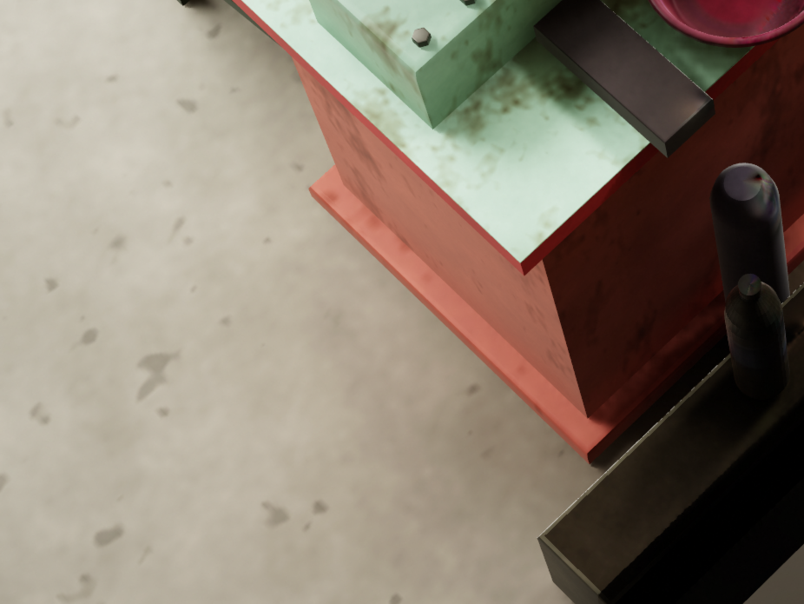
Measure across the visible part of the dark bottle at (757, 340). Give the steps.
Actual size ≈ 7.7 cm
Edges: (729, 345), (785, 337)
Apparent size = √((785 - 729)² + (345 - 337)²) = 57 px
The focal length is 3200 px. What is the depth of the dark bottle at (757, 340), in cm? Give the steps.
Depth = focal length · actual size / apparent size = 3200 · 7.7 / 57 = 432.3 cm
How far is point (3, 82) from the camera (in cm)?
507.9
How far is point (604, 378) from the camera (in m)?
4.622
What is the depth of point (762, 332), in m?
4.255
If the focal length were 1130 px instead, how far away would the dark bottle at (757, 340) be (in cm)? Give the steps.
Depth = focal length · actual size / apparent size = 1130 · 7.7 / 57 = 152.6 cm
